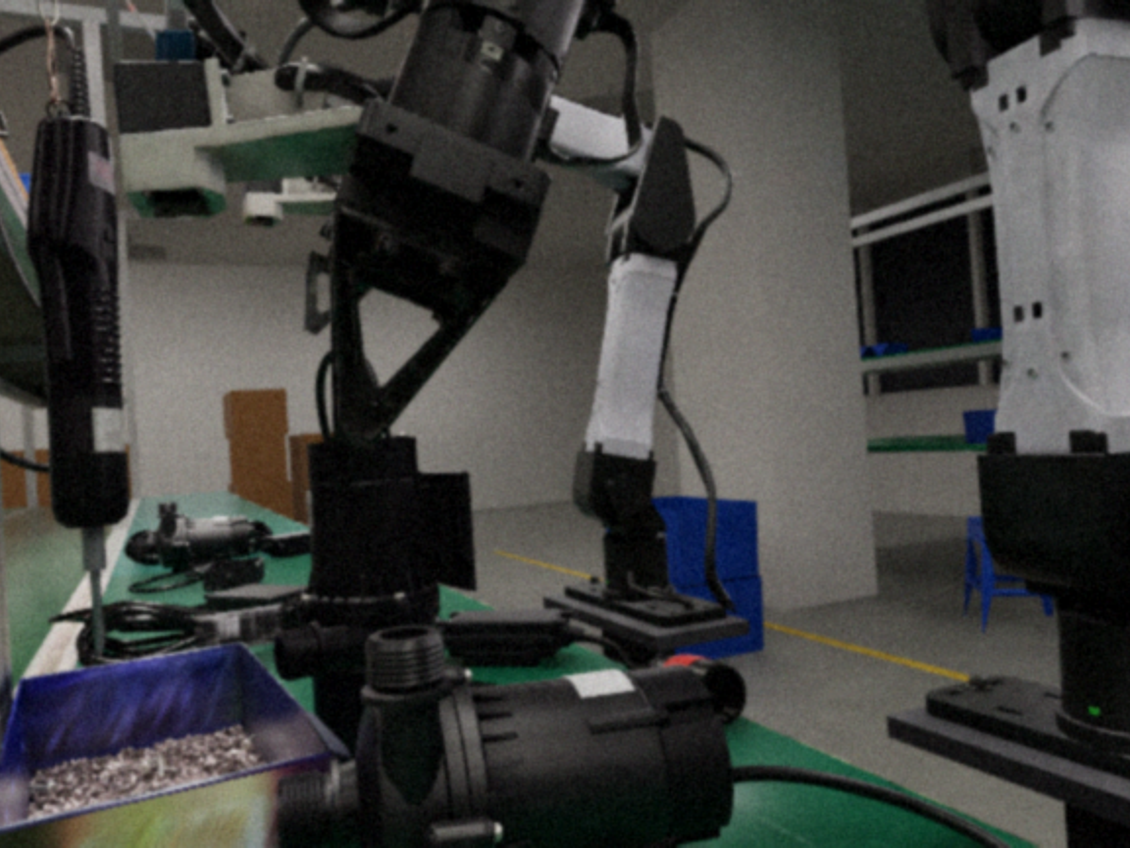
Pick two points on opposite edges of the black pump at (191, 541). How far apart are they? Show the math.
True size: about 13.6 cm
Opposite edges: (157, 535), (248, 552)
Size in the image = sqrt((248 - 157)^2 + (552 - 535)^2) = 93 px
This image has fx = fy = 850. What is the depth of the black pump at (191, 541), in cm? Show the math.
Distance = focal length * true size / size in the image = 850 * 13.6 / 93 = 124.3 cm
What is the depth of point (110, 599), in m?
1.102
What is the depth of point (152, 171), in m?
0.279
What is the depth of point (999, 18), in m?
0.411
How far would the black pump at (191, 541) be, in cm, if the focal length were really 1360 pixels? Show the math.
Distance = focal length * true size / size in the image = 1360 * 13.6 / 93 = 198.9 cm
